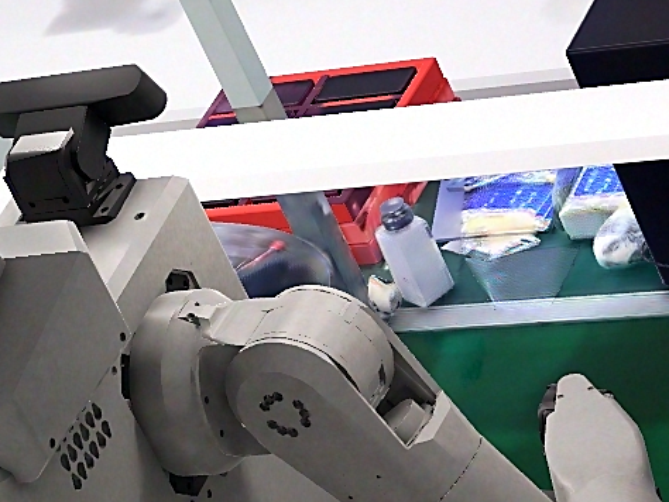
Please determine how far apart the spot at pixel 580,351 and the spot at pixel 253,109 are. Use m. Answer: 0.5
Guess how far the white bottle @ 425,282 is from the lens. Use m. Answer: 4.2
For this image, determine the depth of the spot at pixel 580,351. Use m. Answer: 4.0
What is the depth value of the spot at pixel 395,350 in m? Answer: 2.9
Work out which of the spot at pixel 268,444 and the spot at pixel 572,193 is closer to the camera. Answer: spot at pixel 268,444
